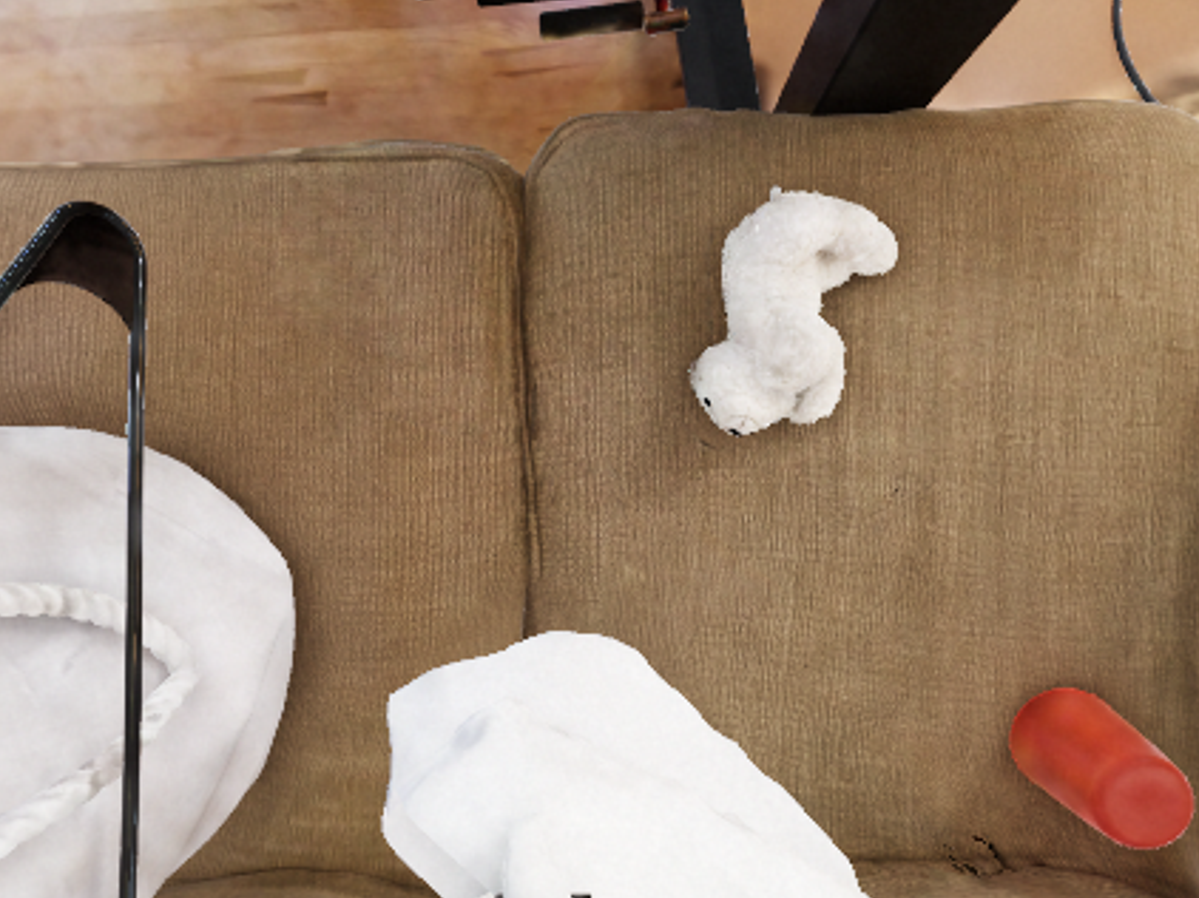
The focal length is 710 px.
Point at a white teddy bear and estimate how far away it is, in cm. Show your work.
Position in the image: (779, 240)
Edge pixels: (735, 434), (832, 198)
Span in pixels = sqrt((832 - 735)^2 + (434 - 198)^2) = 255 px
Physical span: about 16.9 cm
Depth = focal length * physical span / span in pixels = 710 * 16.9 / 255 = 47.1 cm
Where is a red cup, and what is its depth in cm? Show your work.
Position in the image: (1103, 765)
Edge pixels: (1069, 809), (1136, 729)
Span in pixels = sqrt((1136 - 1069)^2 + (809 - 729)^2) = 104 px
Physical span: about 6.8 cm
Depth = focal length * physical span / span in pixels = 710 * 6.8 / 104 = 46.4 cm
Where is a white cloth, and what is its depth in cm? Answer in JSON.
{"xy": [538, 825], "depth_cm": 15.5}
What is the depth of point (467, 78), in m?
1.084
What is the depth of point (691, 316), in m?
0.545
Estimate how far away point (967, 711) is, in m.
0.524
